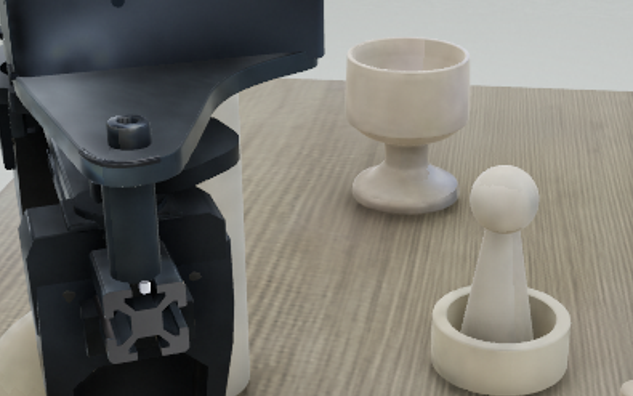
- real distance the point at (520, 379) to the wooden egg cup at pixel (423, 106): 0.132 m.
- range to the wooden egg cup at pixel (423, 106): 0.443 m.
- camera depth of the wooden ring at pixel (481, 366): 0.344 m.
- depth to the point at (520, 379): 0.344 m.
